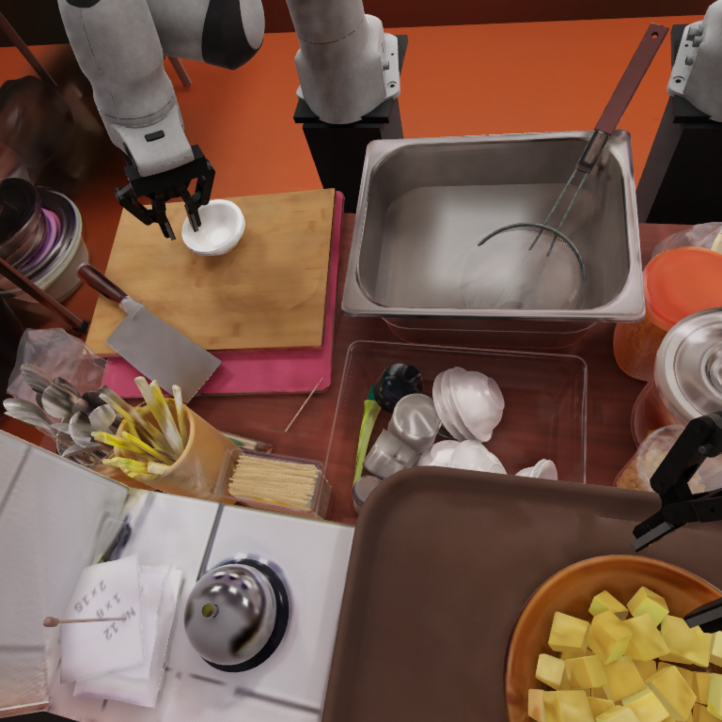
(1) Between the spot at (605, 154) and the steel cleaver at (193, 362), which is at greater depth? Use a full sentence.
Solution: Between the spot at (605, 154) and the steel cleaver at (193, 362), the one lying at greater depth is the steel cleaver at (193, 362).
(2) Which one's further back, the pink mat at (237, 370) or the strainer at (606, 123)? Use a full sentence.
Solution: Of the pink mat at (237, 370) and the strainer at (606, 123), the camera is farther from the pink mat.
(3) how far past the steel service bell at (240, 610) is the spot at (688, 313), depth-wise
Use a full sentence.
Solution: Along the viewing axis, the spot at (688, 313) lies beyond the steel service bell at (240, 610) by 11.4 cm.
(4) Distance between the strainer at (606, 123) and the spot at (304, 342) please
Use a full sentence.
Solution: distance from the strainer at (606, 123) to the spot at (304, 342) is roughly 46.5 cm
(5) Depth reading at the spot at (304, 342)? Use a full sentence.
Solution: Seen from the camera, the spot at (304, 342) lies at a depth of 79.5 cm.
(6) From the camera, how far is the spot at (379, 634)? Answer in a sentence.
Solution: The distance from the camera to the spot at (379, 634) comes out to 48.6 cm.
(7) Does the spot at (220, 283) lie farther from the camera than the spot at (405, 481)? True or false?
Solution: True
